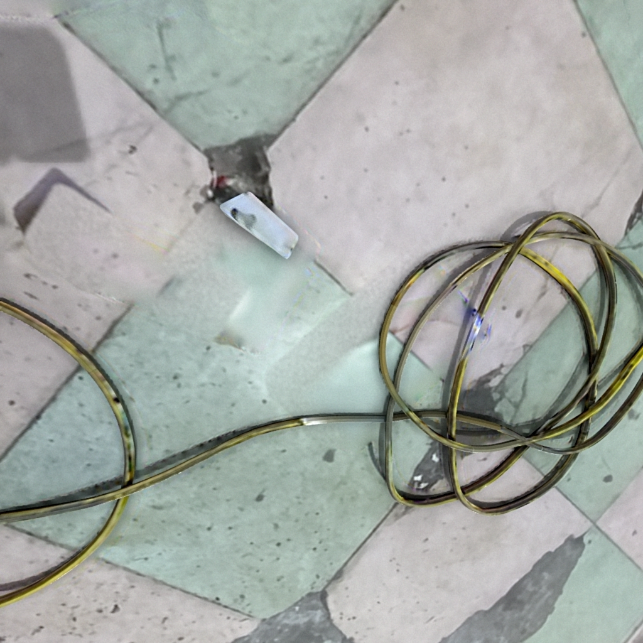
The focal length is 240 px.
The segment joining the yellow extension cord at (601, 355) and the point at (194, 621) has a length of 19 in.
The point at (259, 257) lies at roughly 7 in from the camera.
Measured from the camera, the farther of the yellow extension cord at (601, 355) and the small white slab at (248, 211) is the yellow extension cord.
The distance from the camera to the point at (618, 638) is 16 in.
